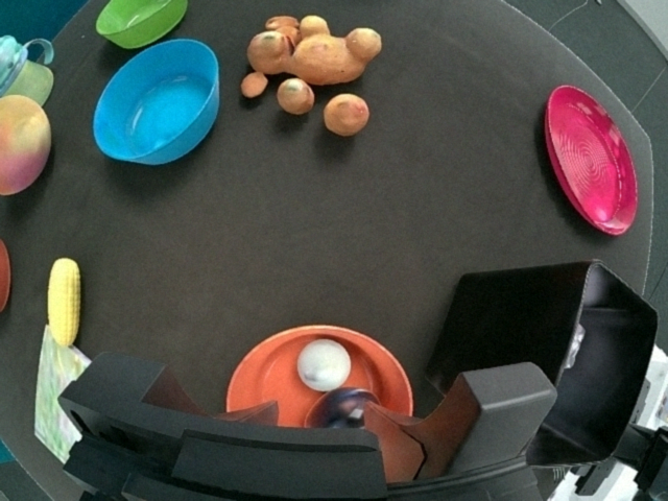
**Question:** The pink plate at (573, 139) is it farther from camera than the white ball at (329, 361)? Write 1 for yes and 0 for no.
**Answer:** 1

**Question:** What distance separates the blue bowl at (135, 113) from the camera?
**Answer:** 208 mm

**Question:** I need to know: is the spot at (642, 353) nearer the camera than the spot at (191, 17) is? Write 1 for yes and 0 for no.
**Answer:** 1

